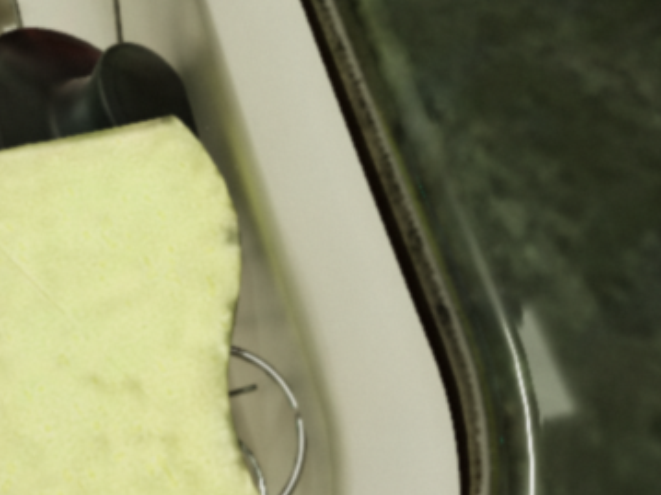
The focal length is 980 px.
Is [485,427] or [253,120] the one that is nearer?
[485,427]

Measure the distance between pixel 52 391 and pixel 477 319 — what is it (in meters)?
0.099

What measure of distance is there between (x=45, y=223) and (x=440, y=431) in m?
0.110

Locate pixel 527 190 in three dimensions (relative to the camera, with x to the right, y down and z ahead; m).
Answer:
(0.038, -0.011, 0.197)

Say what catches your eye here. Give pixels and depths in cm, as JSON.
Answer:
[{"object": "yellow sponge", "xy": [72, 273], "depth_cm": 23.4}]

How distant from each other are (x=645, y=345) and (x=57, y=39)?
8.08 inches

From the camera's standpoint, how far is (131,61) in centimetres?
28.4

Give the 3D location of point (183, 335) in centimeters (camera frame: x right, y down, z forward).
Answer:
(-3.5, 2.1, 22.9)

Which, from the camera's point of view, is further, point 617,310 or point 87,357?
point 87,357

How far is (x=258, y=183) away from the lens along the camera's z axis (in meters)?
0.234

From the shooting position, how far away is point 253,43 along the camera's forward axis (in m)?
0.240

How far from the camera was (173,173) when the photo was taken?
0.251m

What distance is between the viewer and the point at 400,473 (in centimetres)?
20.2

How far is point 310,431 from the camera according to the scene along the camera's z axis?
0.240 m

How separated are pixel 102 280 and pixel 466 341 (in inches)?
3.64

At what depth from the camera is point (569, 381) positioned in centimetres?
18.3

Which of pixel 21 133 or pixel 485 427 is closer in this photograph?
pixel 485 427

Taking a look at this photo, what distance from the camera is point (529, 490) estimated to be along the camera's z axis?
17.5cm
